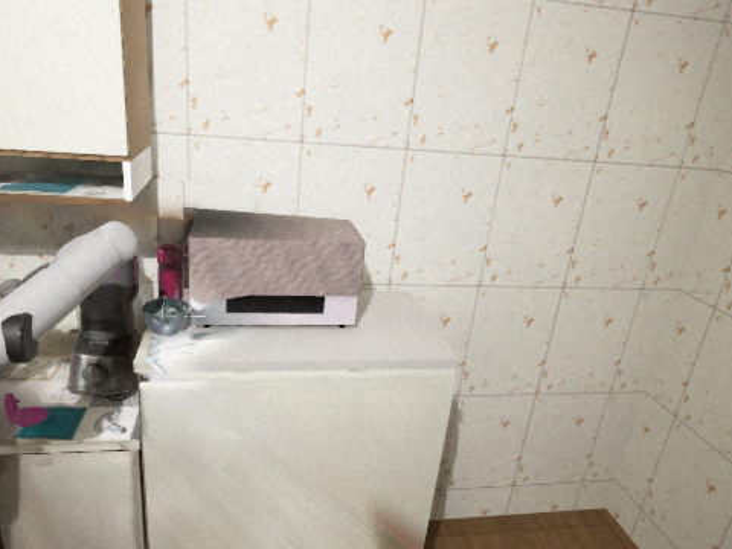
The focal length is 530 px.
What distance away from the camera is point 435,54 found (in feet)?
5.089

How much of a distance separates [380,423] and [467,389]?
0.704 meters

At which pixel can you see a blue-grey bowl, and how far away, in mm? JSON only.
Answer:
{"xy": [171, 327], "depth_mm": 1313}

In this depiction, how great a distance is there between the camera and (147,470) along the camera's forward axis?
131.4cm

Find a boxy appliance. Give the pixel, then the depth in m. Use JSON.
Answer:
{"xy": [305, 253], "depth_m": 1.352}

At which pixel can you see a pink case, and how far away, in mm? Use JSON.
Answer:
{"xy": [37, 417], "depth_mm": 1313}

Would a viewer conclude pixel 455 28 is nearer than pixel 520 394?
Yes

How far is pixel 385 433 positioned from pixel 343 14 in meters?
1.152

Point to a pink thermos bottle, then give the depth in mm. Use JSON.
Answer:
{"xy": [176, 261], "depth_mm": 1469}

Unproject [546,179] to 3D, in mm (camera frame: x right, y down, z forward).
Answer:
(593, -313, 1771)

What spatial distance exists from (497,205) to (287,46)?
0.827 meters

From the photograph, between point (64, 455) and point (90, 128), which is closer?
point (90, 128)

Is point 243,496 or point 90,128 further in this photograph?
point 243,496

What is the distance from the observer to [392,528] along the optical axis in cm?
155.9

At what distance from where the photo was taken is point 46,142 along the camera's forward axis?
113.0 centimetres

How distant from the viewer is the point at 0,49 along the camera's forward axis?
3.449ft

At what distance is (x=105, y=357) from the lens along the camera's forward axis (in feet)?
4.638

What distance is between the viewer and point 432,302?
6.073 feet

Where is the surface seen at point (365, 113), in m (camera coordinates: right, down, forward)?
(-0.003, -0.477, 1.570)

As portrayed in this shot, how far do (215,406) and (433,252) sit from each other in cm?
87.2

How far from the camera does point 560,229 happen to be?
6.073 ft
